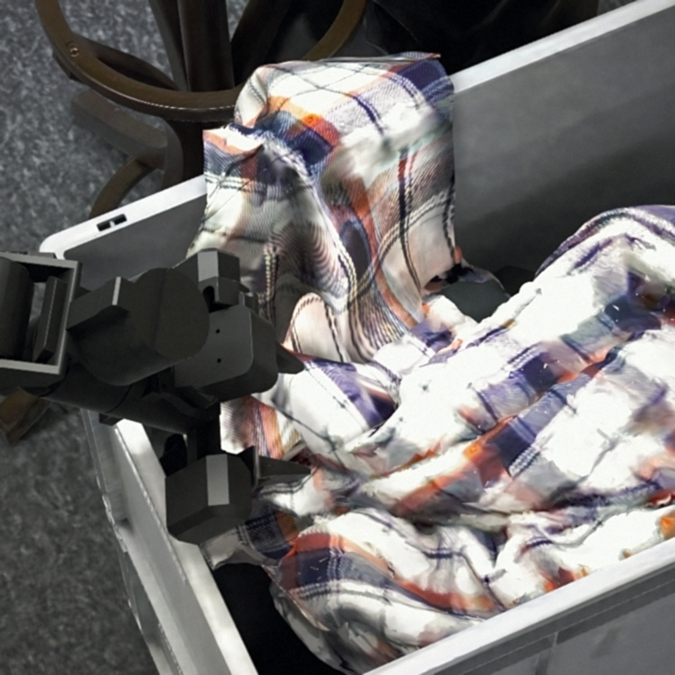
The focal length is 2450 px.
Seen from the camera, of the spot at pixel [272, 28] and the spot at pixel [431, 395] the further one is the spot at pixel [272, 28].
In this image, the depth of the spot at pixel [504, 669] is roughly 1.68 meters.
In the real scene, the spot at pixel [272, 28] and the spot at pixel [431, 395] are separated by 0.50 meters, point to point.
The image puts the spot at pixel [188, 448] at a depth of 1.55 meters.
Between the spot at pixel [68, 62] and the spot at pixel [89, 569], the one that comes first in depth is the spot at pixel [68, 62].
The estimated distance from the spot at pixel [68, 62] to the spot at pixel [237, 5] is 0.72 meters.
The spot at pixel [504, 669] lies at a distance from the spot at pixel [188, 448] of about 0.29 meters.
